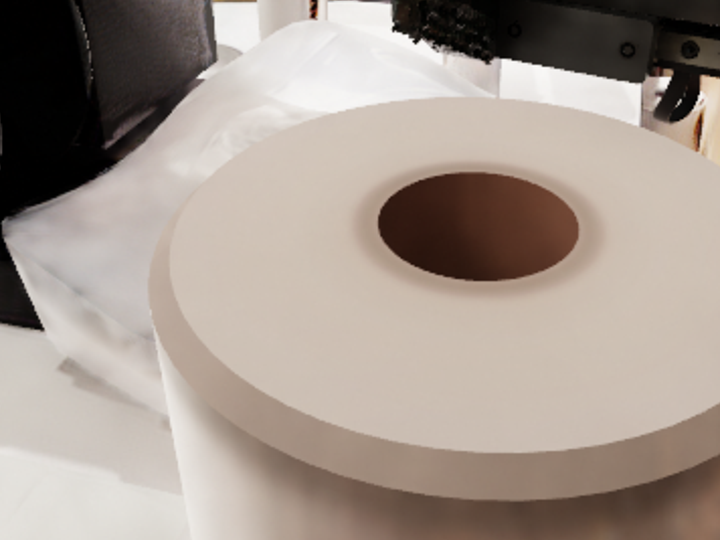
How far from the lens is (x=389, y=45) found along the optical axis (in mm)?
685

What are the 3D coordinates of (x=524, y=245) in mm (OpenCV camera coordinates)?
(34, -5, 175)

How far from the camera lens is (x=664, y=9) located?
255 millimetres

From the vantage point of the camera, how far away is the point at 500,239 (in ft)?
0.584

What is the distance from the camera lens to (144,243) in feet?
1.681

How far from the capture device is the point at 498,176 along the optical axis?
17.0cm

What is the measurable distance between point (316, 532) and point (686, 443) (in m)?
0.051

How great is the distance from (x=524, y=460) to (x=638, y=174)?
78 millimetres

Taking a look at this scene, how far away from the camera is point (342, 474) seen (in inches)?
4.55

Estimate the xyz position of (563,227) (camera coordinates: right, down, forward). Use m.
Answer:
(0.039, -0.008, 0.163)

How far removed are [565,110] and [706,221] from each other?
0.050 m

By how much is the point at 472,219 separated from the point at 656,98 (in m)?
1.375

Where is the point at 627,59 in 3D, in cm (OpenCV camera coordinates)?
(8.4, -6.5, 26.1)

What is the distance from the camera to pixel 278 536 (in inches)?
5.16

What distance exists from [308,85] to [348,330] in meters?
0.542

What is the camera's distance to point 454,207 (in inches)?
6.89

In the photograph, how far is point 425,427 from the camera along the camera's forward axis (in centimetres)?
11.6
